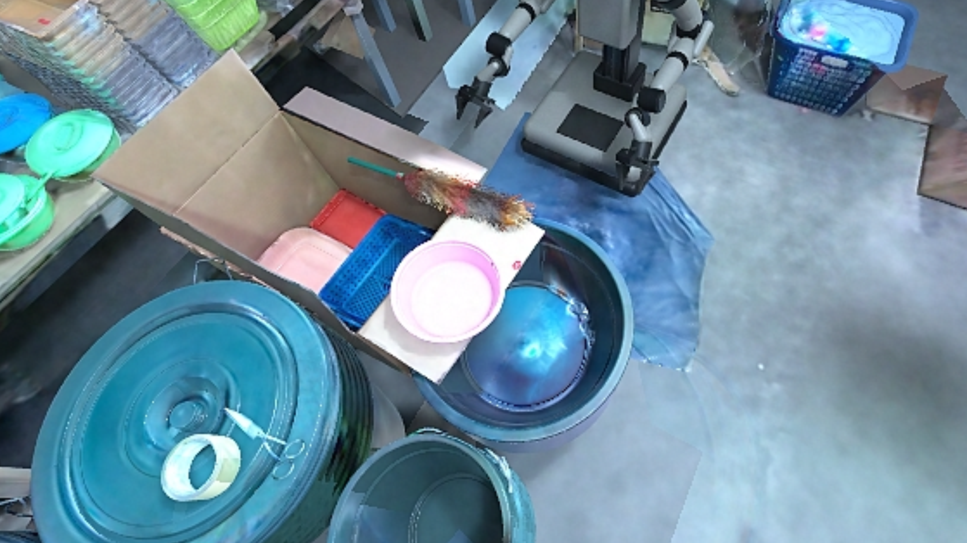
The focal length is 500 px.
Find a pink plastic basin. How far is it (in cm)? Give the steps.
Location: (464, 286)
Edges: (390, 290), (504, 290)
Span in pixels = 504 - 390 = 114 px
True span ≈ 24.7 cm
Depth = focal length * true span / span in pixels = 500 * 24.7 / 114 = 108.3 cm
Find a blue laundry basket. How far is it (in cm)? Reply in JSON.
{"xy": [841, 40], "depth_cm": 175.2}
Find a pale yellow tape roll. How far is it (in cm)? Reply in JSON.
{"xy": [175, 469], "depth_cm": 79.5}
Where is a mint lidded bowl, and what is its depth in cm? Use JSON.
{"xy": [63, 151], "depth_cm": 118.8}
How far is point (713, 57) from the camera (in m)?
2.13
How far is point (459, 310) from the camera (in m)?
1.14
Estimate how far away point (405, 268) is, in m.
1.12
